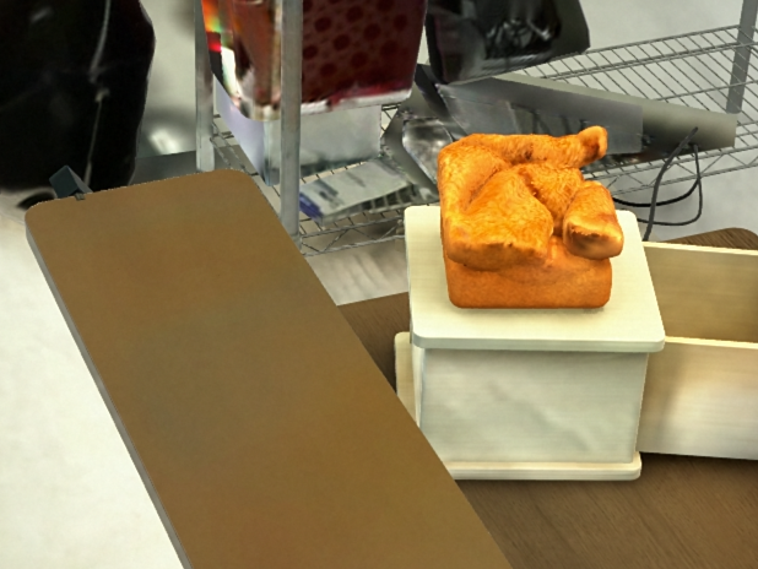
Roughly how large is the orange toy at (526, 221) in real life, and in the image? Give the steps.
Physical size: about 10.6 cm
Endpoints: (440, 227), (616, 216)
Apparent size = sqrt((616 - 440)^2 + (227 - 216)^2) = 176 px
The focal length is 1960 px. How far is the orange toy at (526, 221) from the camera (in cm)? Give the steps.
Depth = focal length * physical size / apparent size = 1960 * 10.6 / 176 = 118.0 cm
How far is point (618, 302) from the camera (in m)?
1.197
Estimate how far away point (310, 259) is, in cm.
272.4
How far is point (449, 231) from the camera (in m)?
1.151
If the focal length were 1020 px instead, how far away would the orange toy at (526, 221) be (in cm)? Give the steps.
Depth = focal length * physical size / apparent size = 1020 * 10.6 / 176 = 61.4 cm
